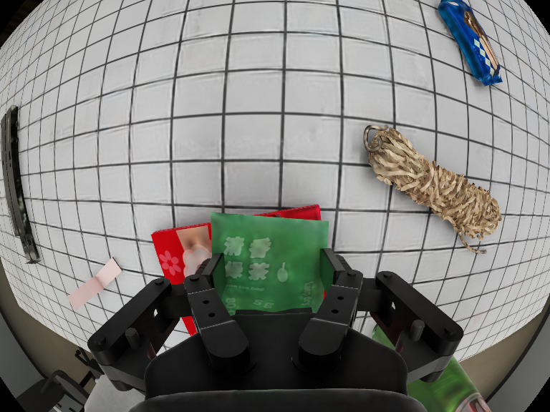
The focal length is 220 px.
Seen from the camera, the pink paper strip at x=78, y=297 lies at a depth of 17 centimetres.
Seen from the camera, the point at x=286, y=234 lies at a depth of 15 centimetres.
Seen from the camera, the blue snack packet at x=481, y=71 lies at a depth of 12 centimetres.
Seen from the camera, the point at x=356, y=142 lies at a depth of 16 centimetres.
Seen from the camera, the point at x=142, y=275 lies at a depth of 20 centimetres.
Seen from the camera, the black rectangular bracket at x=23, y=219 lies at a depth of 19 centimetres.
